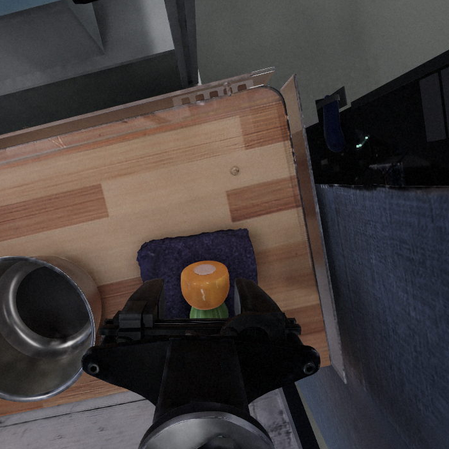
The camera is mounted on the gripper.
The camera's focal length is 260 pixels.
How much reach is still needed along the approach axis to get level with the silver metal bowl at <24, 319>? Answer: 6.3 cm
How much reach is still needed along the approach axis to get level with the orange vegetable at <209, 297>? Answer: 0.9 cm
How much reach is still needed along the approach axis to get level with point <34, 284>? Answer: 6.3 cm
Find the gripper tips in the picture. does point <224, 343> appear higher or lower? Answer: Lower
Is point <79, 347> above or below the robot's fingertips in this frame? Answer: Below
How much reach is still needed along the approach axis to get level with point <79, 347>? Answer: 5.4 cm
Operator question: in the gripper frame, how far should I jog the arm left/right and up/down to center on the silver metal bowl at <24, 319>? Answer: Left by 16.5 cm, then down by 5.4 cm
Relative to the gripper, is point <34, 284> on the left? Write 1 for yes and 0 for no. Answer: 1
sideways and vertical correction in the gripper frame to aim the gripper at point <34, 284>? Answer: Left by 15.3 cm, then down by 2.0 cm
